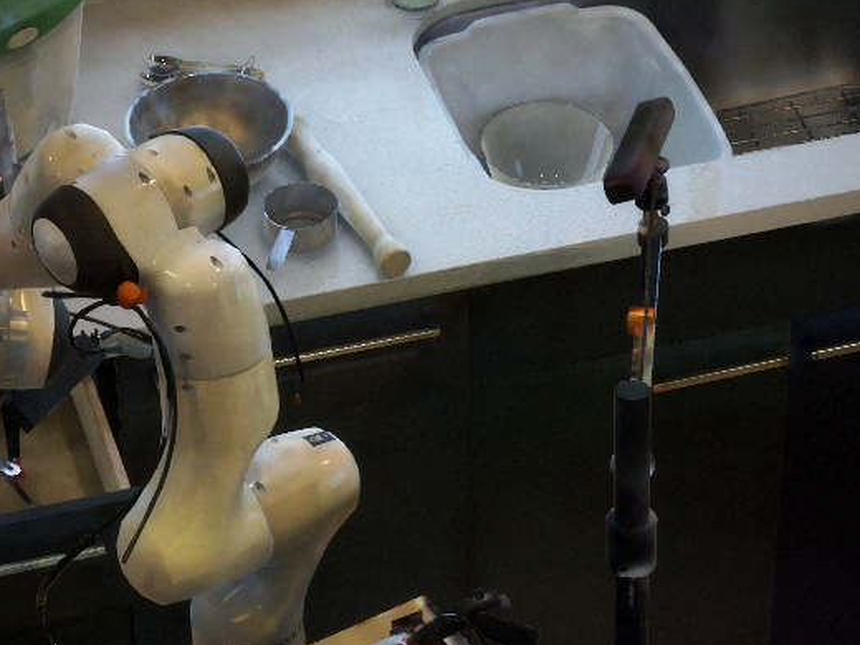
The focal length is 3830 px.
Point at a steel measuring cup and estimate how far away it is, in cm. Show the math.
Location: (306, 217)
Endpoints: (264, 226), (336, 226)
Size in the image = 336 - 264 = 72 px
Actual size ~ 8.2 cm
Distance from the camera = focal length * actual size / size in the image = 3830 * 8.2 / 72 = 436.2 cm
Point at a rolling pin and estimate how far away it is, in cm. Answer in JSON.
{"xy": [351, 209], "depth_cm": 436.8}
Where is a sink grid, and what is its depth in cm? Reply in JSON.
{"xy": [852, 116], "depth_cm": 493.1}
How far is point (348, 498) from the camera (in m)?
3.721
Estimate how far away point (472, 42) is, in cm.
473.0
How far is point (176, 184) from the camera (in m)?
3.561
